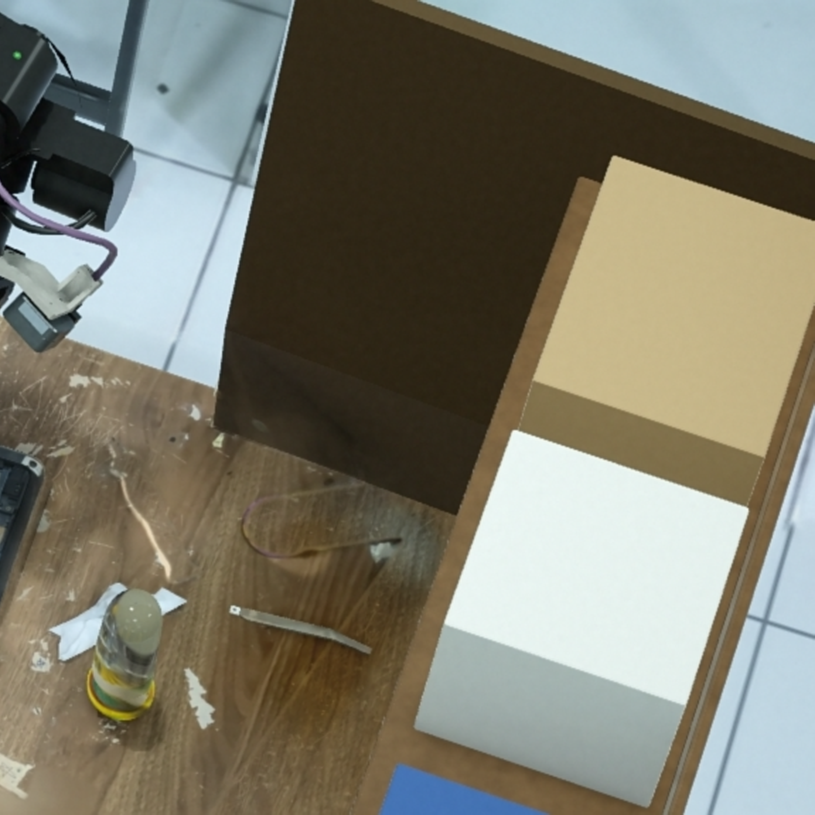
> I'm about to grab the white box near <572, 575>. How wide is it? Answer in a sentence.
My estimate is 16 centimetres.
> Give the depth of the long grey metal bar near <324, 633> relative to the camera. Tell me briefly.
440 centimetres, roughly.
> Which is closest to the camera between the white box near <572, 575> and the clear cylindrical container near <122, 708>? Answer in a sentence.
The white box is in front.
